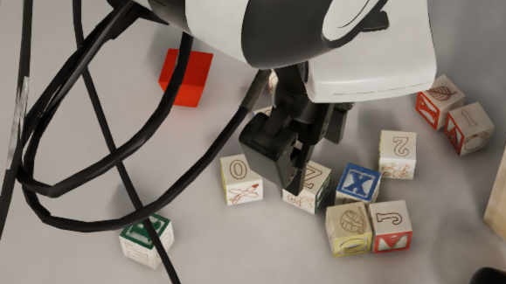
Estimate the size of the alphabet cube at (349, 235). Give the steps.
True size ≈ 4.3 cm
Endpoints: (344, 203), (353, 255)
Apparent size = √((353 − 344)² + (255 − 203)²) = 53 px
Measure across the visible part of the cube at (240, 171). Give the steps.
True size ≈ 4.1 cm
Endpoints: (237, 154), (246, 202)
Apparent size = √((246 − 237)² + (202 − 154)²) = 49 px
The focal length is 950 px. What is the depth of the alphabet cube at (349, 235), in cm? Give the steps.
Distance = focal length × true size ÷ apparent size = 950 × 4.3 ÷ 53 = 77.1 cm
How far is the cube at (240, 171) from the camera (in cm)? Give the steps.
Distance = focal length × true size ÷ apparent size = 950 × 4.1 ÷ 49 = 79.5 cm
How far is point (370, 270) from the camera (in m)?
0.76
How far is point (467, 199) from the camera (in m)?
0.80
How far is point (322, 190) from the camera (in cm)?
78.0
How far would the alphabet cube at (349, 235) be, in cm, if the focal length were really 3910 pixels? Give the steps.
Distance = focal length × true size ÷ apparent size = 3910 × 4.3 ÷ 53 = 317.2 cm
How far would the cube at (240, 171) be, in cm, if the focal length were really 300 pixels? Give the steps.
Distance = focal length × true size ÷ apparent size = 300 × 4.1 ÷ 49 = 25.1 cm
